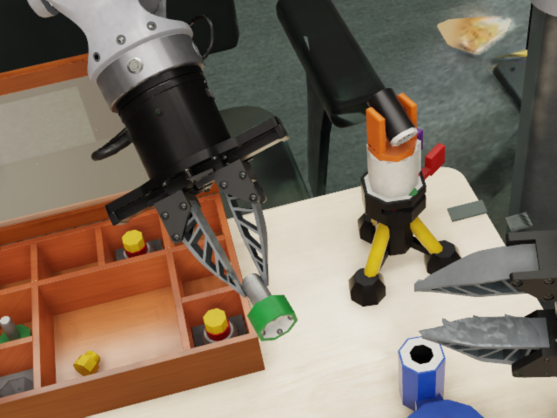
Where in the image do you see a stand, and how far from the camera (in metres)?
(388,220), 0.750 metres

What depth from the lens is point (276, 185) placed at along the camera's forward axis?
45.46 inches

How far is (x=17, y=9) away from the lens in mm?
1121

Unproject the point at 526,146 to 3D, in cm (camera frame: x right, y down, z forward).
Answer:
(27.2, -6.8, 91.2)

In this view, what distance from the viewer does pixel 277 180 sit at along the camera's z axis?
1.16m

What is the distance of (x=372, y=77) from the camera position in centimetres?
92.8

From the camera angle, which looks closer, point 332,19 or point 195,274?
point 195,274

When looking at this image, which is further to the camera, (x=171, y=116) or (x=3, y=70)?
(x=3, y=70)

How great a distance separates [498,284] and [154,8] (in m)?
0.33

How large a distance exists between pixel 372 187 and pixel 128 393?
284 mm

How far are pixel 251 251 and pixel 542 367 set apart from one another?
0.690 feet

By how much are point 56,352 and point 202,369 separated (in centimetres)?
15.9

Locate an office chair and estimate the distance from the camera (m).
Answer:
[332,44], 0.983 m

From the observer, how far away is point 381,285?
79.2cm

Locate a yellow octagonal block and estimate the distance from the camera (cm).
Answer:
[213,316], 74.7 cm

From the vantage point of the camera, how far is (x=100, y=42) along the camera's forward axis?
22.43 inches

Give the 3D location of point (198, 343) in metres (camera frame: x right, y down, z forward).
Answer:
(-0.074, 0.125, 0.771)

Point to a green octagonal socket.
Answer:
[277,316]

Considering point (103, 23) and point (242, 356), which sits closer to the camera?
point (103, 23)

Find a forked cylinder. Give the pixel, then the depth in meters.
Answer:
(399, 145), 0.713 meters

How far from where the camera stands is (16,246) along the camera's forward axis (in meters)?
0.84

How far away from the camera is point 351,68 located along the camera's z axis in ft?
3.10
